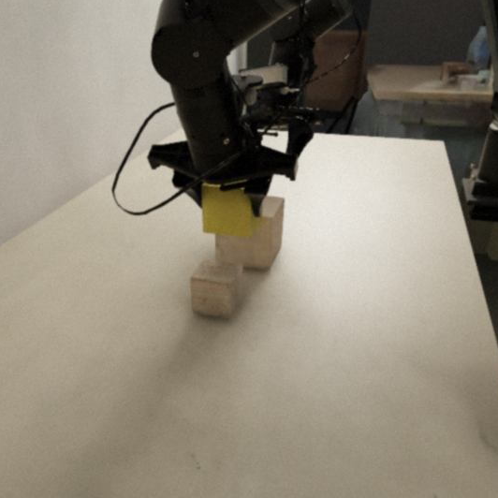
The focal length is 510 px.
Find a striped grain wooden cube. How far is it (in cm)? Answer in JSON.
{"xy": [225, 281], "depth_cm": 58.2}
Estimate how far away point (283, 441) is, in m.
0.443
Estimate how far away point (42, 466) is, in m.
0.422
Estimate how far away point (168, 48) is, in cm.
39.5
